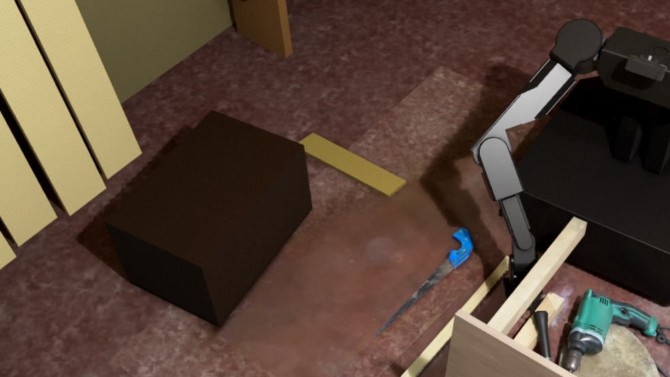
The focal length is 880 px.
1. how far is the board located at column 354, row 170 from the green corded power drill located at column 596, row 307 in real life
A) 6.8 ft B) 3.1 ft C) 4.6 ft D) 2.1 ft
B
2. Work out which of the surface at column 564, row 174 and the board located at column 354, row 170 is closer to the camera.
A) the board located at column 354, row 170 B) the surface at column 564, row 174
B
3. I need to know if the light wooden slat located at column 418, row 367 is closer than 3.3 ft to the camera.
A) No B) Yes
A
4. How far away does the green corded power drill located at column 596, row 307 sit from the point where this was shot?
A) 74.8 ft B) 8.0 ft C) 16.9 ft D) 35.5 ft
B
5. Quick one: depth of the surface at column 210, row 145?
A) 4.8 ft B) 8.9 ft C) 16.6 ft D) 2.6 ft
B
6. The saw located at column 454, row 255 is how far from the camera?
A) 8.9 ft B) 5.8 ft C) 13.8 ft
A
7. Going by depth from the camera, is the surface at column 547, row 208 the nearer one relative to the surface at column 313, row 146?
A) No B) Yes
B
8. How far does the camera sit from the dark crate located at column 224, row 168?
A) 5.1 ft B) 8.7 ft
B
